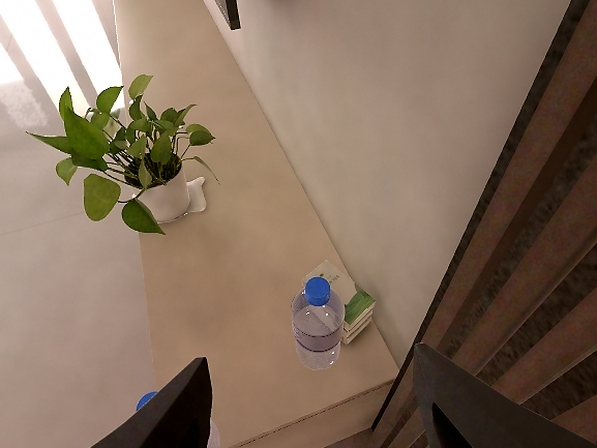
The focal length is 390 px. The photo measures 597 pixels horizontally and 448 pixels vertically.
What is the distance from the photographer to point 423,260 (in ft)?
1.32

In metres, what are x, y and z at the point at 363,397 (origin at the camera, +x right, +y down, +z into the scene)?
(0.095, 0.256, 0.588)

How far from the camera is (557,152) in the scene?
0.624 ft

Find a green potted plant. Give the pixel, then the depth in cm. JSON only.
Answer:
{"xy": [87, 145], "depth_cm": 57.9}

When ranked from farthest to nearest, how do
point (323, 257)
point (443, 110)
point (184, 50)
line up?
point (184, 50) > point (323, 257) > point (443, 110)

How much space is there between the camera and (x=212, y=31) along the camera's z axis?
130.2 centimetres

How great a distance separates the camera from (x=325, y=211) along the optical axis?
2.313 ft

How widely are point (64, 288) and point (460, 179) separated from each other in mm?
1047

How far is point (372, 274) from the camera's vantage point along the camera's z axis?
0.56m

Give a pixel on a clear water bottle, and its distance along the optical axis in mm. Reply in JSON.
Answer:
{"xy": [312, 348], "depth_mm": 497}

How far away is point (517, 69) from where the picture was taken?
22.0 cm

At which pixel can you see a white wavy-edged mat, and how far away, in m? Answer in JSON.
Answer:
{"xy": [193, 205], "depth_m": 0.789}

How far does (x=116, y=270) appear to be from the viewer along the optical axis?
3.420 ft

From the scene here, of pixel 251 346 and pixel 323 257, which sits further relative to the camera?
pixel 323 257

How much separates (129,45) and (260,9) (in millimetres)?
767

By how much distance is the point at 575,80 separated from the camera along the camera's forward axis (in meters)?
0.17

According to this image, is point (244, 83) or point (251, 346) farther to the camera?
point (244, 83)

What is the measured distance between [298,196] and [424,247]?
0.43m

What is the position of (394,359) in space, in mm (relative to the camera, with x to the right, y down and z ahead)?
(142, 200, 587)

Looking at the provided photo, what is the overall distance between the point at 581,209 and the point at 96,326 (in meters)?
1.02
